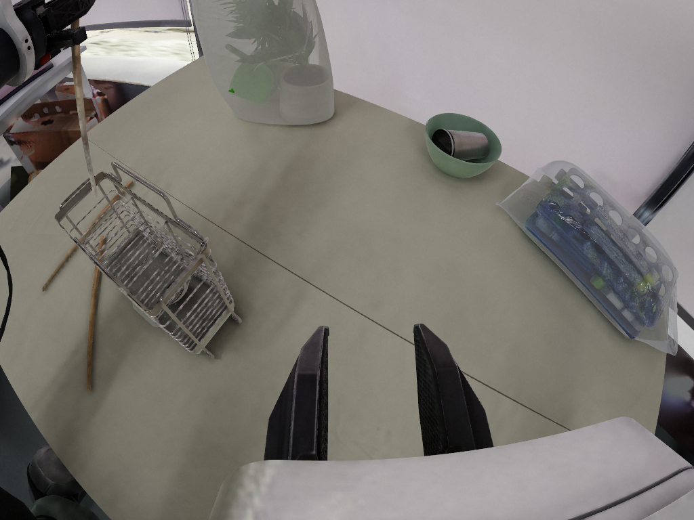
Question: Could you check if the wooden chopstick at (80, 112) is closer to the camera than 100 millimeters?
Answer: nope

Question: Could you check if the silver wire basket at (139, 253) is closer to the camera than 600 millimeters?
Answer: yep

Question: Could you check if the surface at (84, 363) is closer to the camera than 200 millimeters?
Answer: nope

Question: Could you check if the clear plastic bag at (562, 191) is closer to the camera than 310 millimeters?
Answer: nope

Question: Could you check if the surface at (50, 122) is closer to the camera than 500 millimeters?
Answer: nope

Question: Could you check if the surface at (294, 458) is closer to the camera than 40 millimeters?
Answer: nope

